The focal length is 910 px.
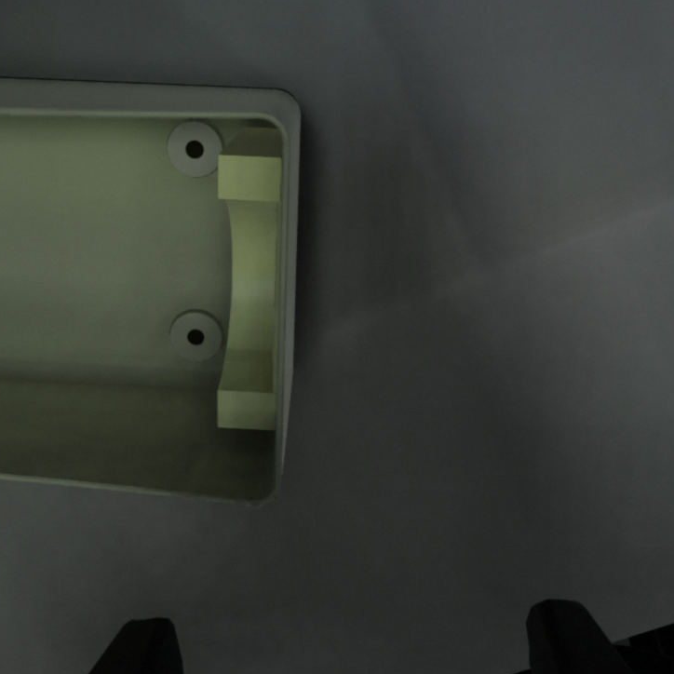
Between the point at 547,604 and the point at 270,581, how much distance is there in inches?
8.16

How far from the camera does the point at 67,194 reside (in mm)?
242

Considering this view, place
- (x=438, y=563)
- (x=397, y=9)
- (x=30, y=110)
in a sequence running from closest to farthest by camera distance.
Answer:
(x=30, y=110)
(x=397, y=9)
(x=438, y=563)

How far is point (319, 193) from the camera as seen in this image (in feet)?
0.807

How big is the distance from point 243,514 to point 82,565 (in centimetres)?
5.6

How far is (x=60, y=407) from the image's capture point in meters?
0.240

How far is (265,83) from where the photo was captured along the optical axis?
23.6cm

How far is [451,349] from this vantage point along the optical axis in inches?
10.27

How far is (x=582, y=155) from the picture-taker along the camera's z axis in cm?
24.0

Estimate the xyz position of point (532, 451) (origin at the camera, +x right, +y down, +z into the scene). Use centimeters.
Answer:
(5.7, 3.3, 27.1)

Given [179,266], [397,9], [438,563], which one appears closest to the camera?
[397,9]

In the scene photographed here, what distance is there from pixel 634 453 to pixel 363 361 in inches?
3.30

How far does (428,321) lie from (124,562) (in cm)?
12.4

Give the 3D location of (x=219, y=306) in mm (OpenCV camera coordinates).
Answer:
(-33, -8, 252)

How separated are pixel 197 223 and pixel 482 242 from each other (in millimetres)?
77

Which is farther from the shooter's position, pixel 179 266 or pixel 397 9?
pixel 179 266

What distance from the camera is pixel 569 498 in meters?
0.276

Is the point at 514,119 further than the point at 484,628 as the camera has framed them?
No

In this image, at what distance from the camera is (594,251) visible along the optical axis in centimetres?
24.9

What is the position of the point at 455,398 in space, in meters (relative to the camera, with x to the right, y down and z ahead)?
(0.034, 0.018, 0.266)

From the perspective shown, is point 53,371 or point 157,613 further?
point 157,613

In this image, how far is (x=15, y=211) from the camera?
245mm
